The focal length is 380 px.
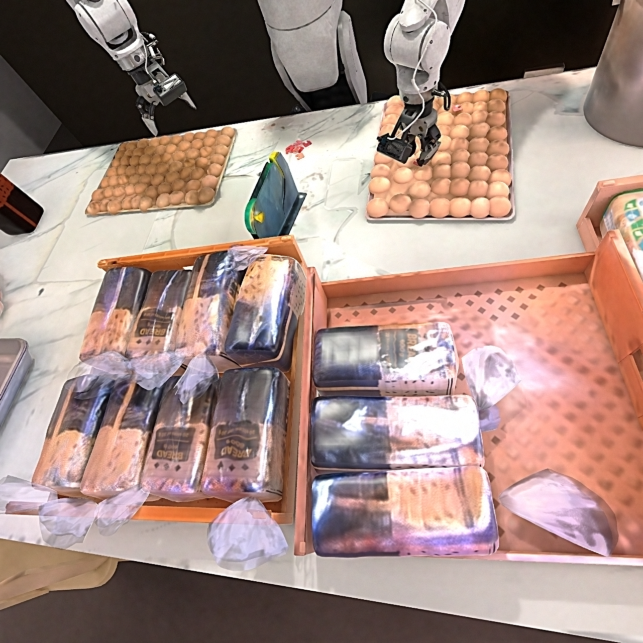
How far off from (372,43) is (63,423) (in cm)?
185.0

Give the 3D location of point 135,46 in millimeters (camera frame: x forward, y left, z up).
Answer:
(840, 414, 613)

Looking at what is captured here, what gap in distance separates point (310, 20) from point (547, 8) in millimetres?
1126

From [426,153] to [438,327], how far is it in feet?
1.469

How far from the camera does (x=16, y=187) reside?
116.2cm

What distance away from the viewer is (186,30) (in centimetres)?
168.7

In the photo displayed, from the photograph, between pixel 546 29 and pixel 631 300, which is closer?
pixel 631 300

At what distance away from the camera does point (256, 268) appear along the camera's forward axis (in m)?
0.763

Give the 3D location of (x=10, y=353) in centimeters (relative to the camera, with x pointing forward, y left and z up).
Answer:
(95.0, 78.4, -8.2)

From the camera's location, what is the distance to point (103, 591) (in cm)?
132.7

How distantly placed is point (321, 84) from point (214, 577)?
1643 millimetres

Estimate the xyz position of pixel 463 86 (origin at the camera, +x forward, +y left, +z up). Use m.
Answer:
(1.785, -0.673, 1.113)

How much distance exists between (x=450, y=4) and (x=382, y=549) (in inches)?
35.16

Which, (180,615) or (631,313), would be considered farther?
(180,615)

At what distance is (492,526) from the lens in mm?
486

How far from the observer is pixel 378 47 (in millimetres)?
1671

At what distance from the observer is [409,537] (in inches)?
19.43

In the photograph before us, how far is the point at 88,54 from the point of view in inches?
71.78

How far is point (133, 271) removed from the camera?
0.840 metres

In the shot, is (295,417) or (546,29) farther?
(546,29)

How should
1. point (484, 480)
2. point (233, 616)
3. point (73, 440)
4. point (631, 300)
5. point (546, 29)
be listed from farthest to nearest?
point (546, 29) → point (233, 616) → point (73, 440) → point (631, 300) → point (484, 480)

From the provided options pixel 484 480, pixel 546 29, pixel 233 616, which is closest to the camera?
pixel 484 480

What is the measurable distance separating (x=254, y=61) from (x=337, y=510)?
77.77 inches
